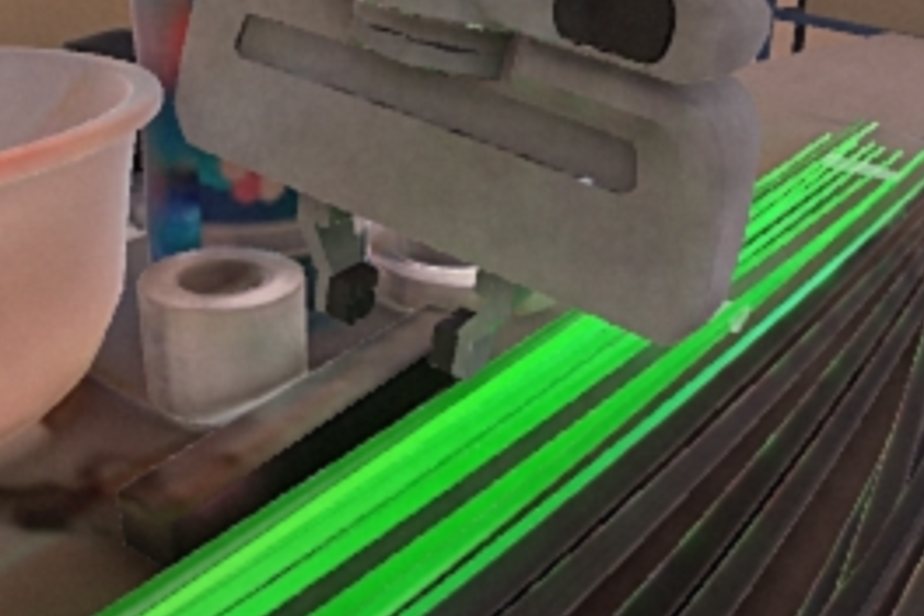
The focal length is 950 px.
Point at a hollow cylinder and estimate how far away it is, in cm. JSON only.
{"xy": [239, 323], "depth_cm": 31.8}
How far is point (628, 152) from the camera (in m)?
0.252
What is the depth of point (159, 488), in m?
0.258
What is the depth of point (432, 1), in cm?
23.3
